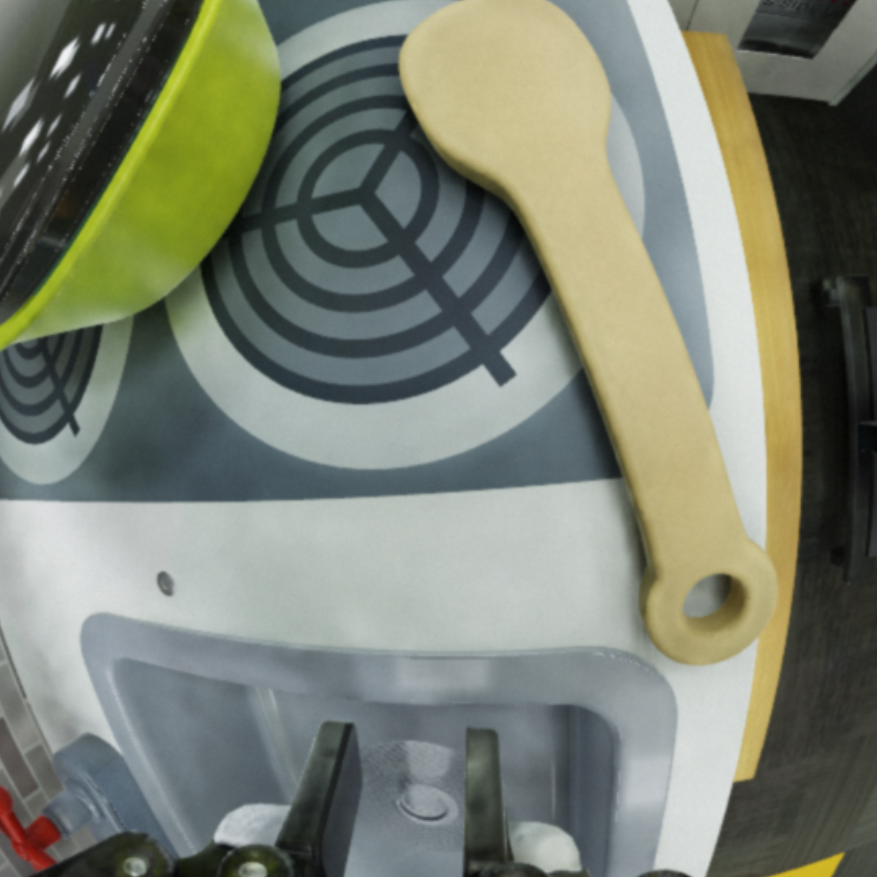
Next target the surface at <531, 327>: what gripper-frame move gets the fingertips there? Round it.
right by 2 centimeters / up by 9 centimeters / forward by 1 centimeter
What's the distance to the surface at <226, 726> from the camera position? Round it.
17 centimeters
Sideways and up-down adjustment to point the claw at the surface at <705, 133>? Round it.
right by 6 centimeters / up by 13 centimeters
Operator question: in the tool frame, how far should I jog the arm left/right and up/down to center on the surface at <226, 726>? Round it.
left by 9 centimeters / down by 7 centimeters
